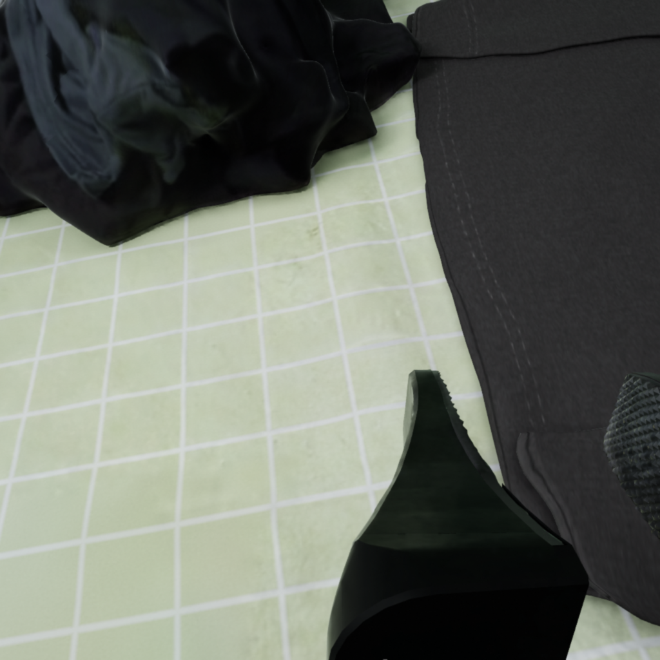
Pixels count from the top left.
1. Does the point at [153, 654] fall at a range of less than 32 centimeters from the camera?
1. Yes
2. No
1
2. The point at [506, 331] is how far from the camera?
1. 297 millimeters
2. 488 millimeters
1
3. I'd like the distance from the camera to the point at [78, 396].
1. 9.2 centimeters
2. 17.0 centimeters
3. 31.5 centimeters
3
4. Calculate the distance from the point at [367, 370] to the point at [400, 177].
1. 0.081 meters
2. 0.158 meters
2
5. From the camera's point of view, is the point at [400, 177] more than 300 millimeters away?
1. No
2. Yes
2
